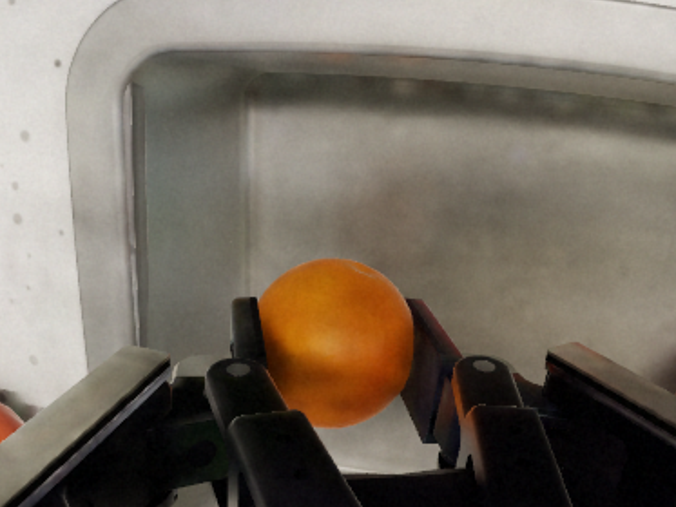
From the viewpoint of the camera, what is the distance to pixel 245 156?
0.686 ft

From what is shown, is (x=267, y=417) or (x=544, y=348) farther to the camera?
(x=544, y=348)

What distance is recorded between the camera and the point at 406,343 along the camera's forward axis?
0.507 ft

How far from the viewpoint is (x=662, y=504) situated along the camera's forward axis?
10.7cm

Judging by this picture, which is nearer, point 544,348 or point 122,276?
point 122,276

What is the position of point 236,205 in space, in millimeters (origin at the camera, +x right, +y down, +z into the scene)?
(-32, -15, 208)

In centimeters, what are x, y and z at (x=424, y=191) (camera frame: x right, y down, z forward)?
(2.7, -1.9, 20.4)

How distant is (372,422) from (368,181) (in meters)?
0.086

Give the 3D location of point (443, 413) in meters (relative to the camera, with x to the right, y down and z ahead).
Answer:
(0.023, 0.034, 0.139)

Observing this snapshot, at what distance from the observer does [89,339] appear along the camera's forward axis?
16.2 centimetres

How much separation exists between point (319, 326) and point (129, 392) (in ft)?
0.177

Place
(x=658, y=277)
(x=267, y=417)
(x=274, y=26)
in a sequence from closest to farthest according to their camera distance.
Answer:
(x=267, y=417) < (x=274, y=26) < (x=658, y=277)

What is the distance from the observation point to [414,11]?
4.88 inches

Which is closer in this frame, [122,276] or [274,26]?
[274,26]

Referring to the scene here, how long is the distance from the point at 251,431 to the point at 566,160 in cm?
13.8

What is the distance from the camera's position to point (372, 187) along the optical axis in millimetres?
207

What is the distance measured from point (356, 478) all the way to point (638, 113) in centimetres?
14.4

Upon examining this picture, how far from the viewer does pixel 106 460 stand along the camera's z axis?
3.82 inches

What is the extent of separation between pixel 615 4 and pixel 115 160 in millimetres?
112

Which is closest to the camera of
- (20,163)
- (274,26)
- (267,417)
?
(267,417)

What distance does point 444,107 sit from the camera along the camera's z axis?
19.5cm

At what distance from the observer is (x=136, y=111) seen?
0.146 m

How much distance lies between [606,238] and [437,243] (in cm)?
5.4
